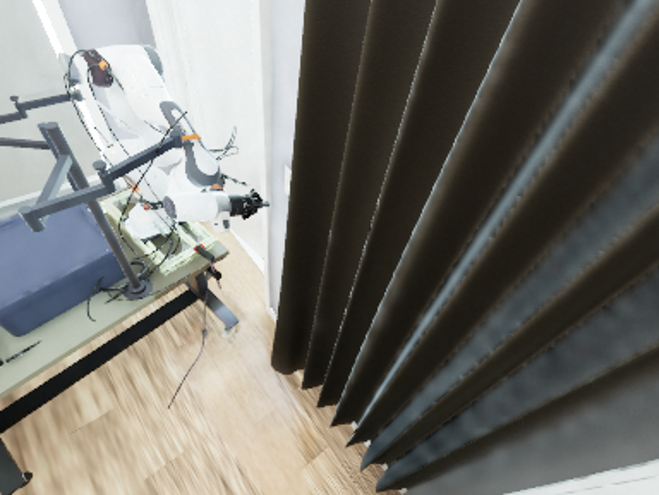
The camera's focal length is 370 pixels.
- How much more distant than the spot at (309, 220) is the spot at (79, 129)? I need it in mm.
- about 868 mm
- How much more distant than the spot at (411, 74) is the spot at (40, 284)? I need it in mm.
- about 612 mm
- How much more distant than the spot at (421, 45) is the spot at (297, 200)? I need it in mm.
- about 389 mm
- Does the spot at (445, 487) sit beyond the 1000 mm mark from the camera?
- yes
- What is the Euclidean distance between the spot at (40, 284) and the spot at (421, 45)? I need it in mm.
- about 1368 mm
